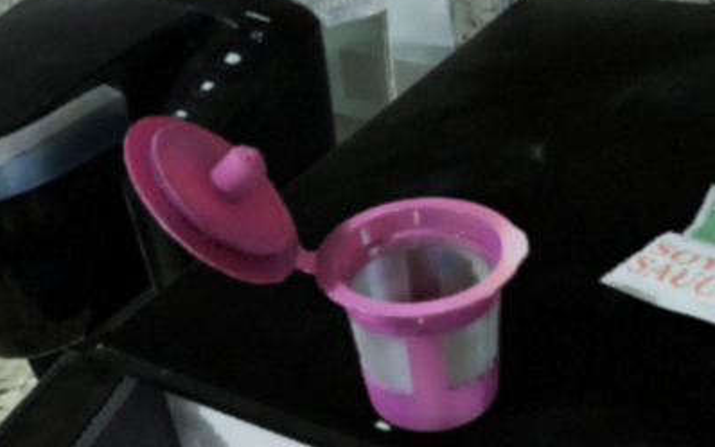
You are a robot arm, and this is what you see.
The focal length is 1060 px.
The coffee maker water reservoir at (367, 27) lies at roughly 54.1 cm from the camera.
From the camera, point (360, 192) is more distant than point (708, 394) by 10.8 cm.
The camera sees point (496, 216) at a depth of 27.2 cm.
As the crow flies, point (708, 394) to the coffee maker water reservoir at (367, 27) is 31.8 cm.
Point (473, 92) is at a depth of 43.7 cm.
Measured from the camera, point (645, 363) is 28.3 cm away.
